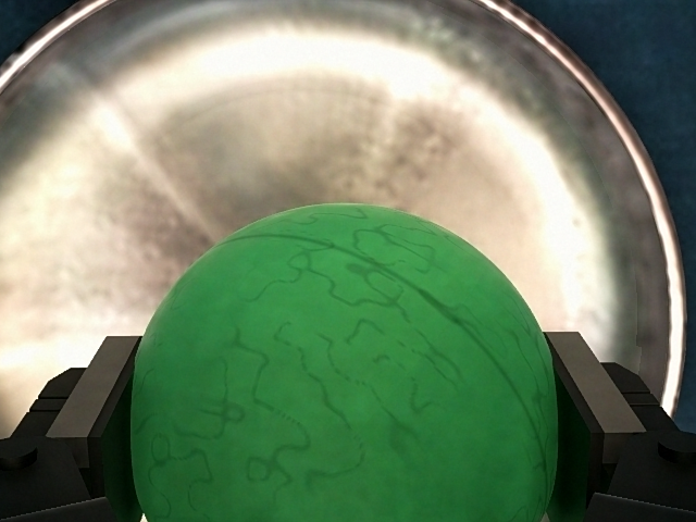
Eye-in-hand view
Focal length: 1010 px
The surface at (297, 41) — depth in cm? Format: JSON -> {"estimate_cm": 18.2}
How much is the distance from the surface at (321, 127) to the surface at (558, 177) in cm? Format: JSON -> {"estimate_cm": 4.5}
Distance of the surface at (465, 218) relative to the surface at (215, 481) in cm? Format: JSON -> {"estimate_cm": 8.6}
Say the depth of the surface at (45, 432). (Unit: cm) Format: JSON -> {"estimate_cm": 12.7}
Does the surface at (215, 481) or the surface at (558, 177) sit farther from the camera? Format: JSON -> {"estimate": "surface at (558, 177)"}
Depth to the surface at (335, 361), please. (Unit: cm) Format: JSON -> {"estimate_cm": 11.8}
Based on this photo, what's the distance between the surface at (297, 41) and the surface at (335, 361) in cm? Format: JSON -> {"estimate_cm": 8.3}
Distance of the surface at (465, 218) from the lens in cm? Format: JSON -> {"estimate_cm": 18.9}
